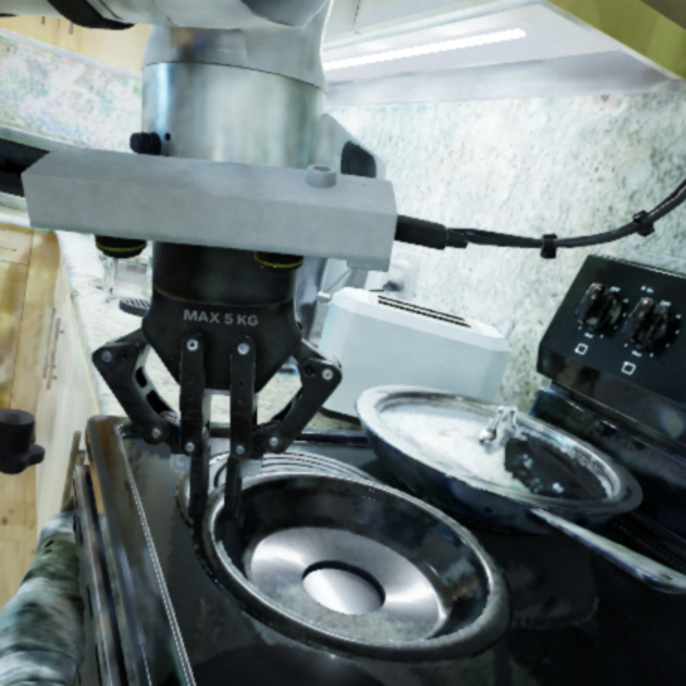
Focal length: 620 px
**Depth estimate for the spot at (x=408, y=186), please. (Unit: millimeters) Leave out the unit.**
1368

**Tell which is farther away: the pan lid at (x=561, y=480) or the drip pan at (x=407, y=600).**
pan lid

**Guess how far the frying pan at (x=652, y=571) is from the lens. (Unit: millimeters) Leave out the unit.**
343

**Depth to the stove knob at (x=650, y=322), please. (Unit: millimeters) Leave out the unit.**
692

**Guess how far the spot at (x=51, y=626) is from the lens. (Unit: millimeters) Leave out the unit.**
407

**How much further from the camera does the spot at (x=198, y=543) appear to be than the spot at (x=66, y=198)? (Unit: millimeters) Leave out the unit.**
96

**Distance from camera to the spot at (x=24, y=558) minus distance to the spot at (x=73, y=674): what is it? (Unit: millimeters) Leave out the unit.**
1358

